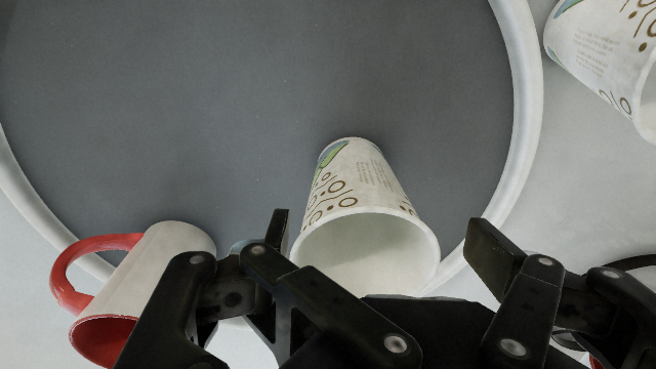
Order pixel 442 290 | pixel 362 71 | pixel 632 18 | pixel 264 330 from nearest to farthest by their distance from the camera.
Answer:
pixel 264 330 < pixel 632 18 < pixel 362 71 < pixel 442 290

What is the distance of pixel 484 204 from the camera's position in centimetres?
31.8

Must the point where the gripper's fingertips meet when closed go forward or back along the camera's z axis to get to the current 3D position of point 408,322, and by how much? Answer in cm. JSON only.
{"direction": "back", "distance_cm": 8.6}

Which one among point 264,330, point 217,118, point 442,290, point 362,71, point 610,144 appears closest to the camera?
point 264,330

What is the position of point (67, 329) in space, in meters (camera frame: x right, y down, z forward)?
(-0.370, 0.206, 0.471)

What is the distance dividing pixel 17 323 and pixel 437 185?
1.921 feet

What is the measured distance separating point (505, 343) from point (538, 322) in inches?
0.56

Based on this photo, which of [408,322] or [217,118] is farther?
[217,118]

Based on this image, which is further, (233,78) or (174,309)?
(233,78)

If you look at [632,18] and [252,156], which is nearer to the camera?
[632,18]

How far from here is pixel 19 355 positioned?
510 mm

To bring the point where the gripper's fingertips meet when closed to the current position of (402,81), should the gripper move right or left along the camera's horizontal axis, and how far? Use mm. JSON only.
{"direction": "right", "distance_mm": 32}

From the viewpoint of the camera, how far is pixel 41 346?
1.630 ft

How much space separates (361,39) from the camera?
231 mm

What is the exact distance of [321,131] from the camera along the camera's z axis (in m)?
0.271

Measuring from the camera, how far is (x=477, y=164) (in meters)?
0.292

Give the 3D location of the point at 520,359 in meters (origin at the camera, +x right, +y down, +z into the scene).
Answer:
(0.040, 0.037, 0.070)

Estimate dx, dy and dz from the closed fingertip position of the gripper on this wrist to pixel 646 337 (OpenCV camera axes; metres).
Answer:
(0.065, 0.024, -0.081)

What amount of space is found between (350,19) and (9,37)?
0.234 meters

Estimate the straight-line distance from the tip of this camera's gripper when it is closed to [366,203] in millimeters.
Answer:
12

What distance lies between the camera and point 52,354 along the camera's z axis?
509 mm

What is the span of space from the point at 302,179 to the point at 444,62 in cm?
14.8

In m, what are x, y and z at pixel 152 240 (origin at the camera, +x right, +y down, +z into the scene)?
(-0.158, 0.050, 0.299)

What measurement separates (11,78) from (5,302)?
35.5 centimetres

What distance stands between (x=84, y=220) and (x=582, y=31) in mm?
433

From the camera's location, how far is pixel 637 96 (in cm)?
16.3

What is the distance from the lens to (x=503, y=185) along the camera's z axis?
30.2 centimetres
